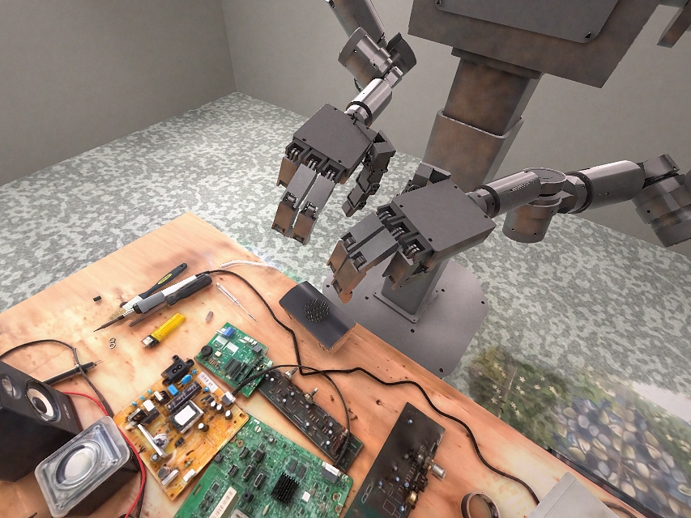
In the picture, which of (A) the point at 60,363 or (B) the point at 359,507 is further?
(A) the point at 60,363

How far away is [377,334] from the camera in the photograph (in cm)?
97.2

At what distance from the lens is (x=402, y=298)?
1.00m

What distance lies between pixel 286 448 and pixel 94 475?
0.24m

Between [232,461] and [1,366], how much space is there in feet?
1.04

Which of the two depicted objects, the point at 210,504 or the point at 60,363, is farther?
the point at 60,363

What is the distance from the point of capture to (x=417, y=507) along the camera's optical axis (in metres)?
0.42

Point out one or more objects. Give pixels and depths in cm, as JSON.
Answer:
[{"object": "small green circuit board", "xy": [226, 354], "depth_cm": 53.1}, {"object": "dark circuit board", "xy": [404, 461], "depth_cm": 45.5}, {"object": "casing", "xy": [320, 312], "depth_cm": 53.6}, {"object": "box shaped speaker", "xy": [64, 490], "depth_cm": 34.8}, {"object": "yellow circuit board", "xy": [170, 435], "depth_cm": 44.8}]

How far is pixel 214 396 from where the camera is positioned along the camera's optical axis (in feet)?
1.60

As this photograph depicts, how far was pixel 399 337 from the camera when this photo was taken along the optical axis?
97.4cm

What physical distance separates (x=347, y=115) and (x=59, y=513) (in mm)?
628

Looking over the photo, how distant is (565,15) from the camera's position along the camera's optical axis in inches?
15.83

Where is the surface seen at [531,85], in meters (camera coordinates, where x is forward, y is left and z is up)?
(0.522, -0.315, 0.295)

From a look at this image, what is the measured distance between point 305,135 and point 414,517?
1.814ft

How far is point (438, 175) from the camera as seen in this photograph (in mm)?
425

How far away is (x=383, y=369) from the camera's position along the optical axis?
1.803ft

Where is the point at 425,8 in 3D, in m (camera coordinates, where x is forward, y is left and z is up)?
(0.497, -0.130, 0.409)

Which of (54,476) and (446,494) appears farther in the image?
(446,494)
